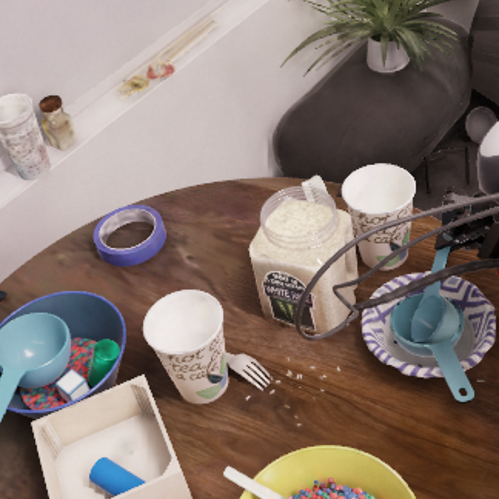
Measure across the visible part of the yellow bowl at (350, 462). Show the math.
Actual size: about 13.1 cm
Opposite edges: (263, 468), (401, 477)
Apparent size = sqrt((401 - 263)^2 + (477 - 468)^2) = 138 px
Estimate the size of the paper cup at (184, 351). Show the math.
Actual size: about 12.9 cm
Opposite edges: (180, 291), (189, 401)
Apparent size = sqrt((189 - 180)^2 + (401 - 291)^2) = 110 px
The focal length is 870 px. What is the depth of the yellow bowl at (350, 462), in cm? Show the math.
Depth = focal length * actual size / apparent size = 870 * 13.1 / 138 = 82.6 cm
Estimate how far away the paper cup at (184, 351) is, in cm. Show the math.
Depth = focal length * actual size / apparent size = 870 * 12.9 / 110 = 102.0 cm
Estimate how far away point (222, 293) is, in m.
1.11
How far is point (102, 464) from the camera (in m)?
0.91
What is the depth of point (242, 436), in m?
0.95
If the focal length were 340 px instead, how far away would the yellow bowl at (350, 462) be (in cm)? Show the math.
Depth = focal length * actual size / apparent size = 340 * 13.1 / 138 = 32.3 cm
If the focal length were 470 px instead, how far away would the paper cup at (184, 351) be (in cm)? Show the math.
Depth = focal length * actual size / apparent size = 470 * 12.9 / 110 = 55.1 cm
